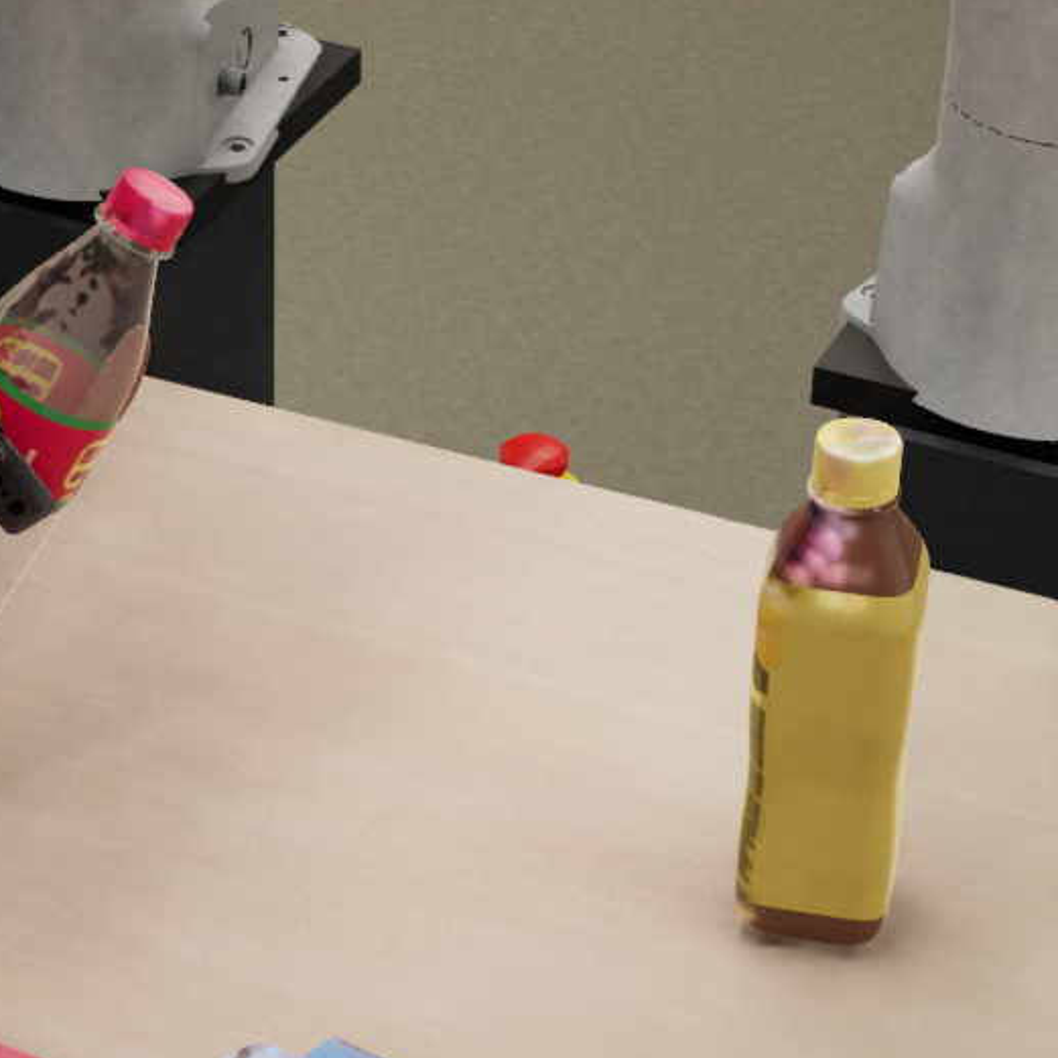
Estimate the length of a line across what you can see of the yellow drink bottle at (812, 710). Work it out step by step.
Physical size ≈ 5.7 cm
Opposite edges: (749, 703), (909, 721)
Apparent size = sqrt((909 - 749)^2 + (721 - 703)^2) = 161 px
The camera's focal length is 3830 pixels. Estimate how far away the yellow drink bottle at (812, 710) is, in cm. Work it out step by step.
Depth = focal length * physical size / apparent size = 3830 * 5.7 / 161 = 135.6 cm
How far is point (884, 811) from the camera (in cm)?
140.5
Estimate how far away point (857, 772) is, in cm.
139.7
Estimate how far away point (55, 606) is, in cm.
165.9
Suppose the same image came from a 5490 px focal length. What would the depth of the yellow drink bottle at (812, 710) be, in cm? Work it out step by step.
Depth = focal length * physical size / apparent size = 5490 * 5.7 / 161 = 194.4 cm
